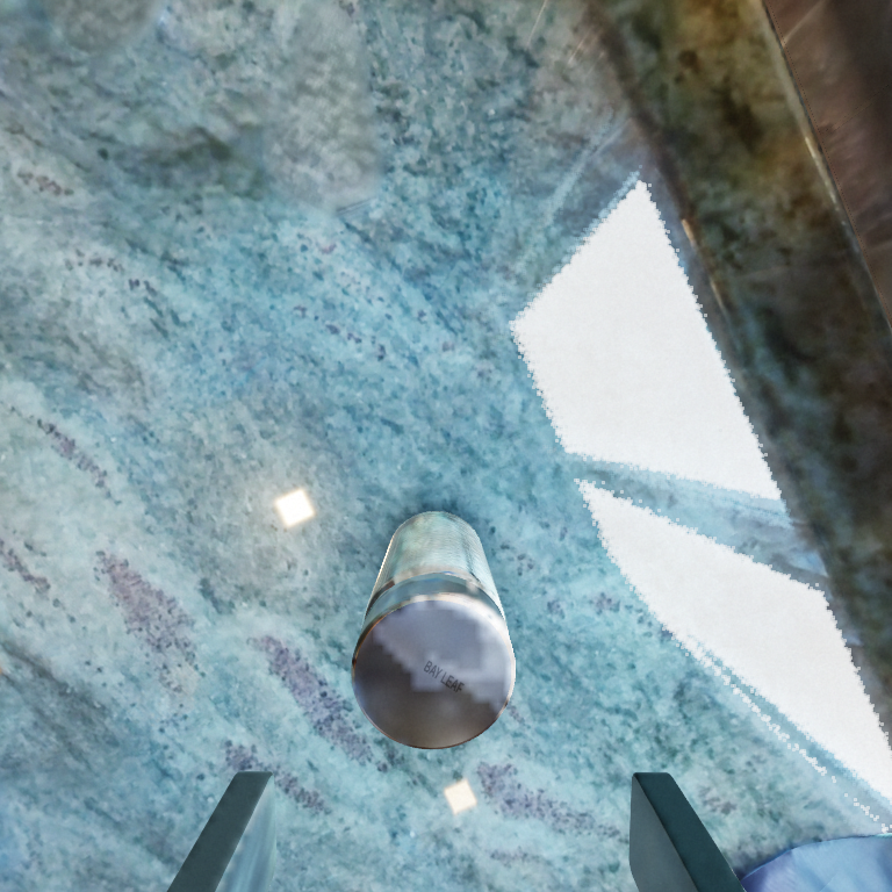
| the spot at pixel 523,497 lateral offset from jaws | 0.036 m right. |
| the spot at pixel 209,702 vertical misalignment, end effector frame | 0.064 m down. |
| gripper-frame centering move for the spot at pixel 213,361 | 0.108 m left and 0.101 m up. |
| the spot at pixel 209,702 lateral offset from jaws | 0.117 m left. |
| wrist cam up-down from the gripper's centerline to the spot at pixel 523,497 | 0.037 m up. |
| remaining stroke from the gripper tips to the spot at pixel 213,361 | 0.113 m. |
